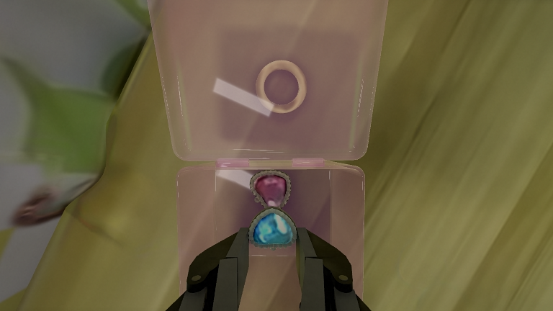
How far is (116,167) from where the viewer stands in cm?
14.6

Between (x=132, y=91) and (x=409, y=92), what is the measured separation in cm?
21.9

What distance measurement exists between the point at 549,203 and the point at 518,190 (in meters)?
0.03

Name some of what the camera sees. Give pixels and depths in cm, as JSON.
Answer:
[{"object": "blue pendant", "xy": [279, 224], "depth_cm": 11.8}, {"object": "pink pendant", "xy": [270, 187], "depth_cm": 13.6}]

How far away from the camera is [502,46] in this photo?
0.14 metres

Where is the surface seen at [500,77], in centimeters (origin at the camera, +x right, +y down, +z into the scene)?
(17.7, -6.2, 14.3)

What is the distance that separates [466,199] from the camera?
0.15 m

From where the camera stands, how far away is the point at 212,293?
0.281 ft

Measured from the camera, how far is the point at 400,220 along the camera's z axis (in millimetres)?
149

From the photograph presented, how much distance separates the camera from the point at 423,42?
0.14 meters

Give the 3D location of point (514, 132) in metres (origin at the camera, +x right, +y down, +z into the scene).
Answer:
(0.191, -0.019, 0.145)

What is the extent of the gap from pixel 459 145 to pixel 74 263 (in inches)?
12.95

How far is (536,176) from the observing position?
0.483ft

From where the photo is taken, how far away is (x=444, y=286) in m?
0.15

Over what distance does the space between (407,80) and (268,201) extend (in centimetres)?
14.6
